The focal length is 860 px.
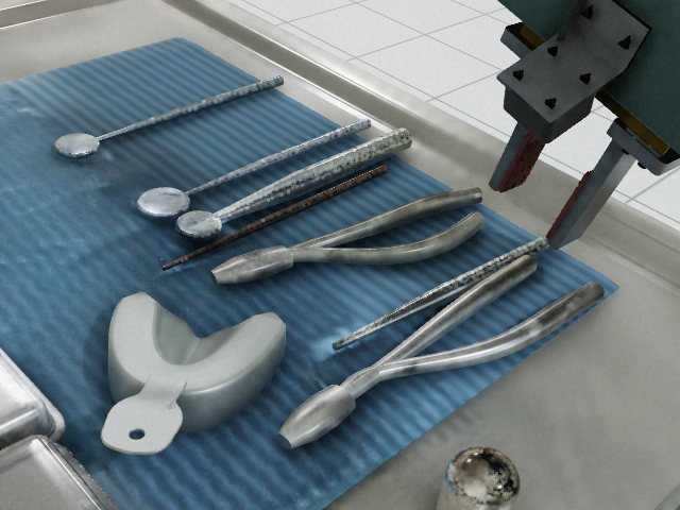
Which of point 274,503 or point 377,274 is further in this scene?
point 377,274

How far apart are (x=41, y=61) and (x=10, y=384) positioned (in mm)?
289

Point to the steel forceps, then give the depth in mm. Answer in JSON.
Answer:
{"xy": [431, 204], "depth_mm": 405}

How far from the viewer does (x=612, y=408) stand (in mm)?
321

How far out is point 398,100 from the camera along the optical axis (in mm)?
498

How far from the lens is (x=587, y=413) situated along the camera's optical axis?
31.7 cm

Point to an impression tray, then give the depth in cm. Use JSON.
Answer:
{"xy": [217, 376], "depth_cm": 29.2}

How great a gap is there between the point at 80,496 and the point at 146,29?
38.6 cm

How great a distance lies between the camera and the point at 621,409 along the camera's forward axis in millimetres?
321

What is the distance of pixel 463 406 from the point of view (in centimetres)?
31.5

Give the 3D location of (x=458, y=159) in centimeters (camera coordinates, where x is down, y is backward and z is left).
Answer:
(-5.1, -46.0, -6.4)

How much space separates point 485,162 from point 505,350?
0.498ft

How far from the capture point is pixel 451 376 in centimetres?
32.4

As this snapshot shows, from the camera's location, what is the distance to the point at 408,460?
0.293m

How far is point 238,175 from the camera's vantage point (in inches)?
16.47

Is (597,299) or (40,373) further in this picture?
(597,299)

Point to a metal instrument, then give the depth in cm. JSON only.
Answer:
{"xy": [379, 149], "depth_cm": 43.9}

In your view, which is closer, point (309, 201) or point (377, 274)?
point (377, 274)

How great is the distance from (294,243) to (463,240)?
77 mm

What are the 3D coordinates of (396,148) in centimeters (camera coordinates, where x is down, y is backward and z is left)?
(-5.6, -44.8, -3.0)
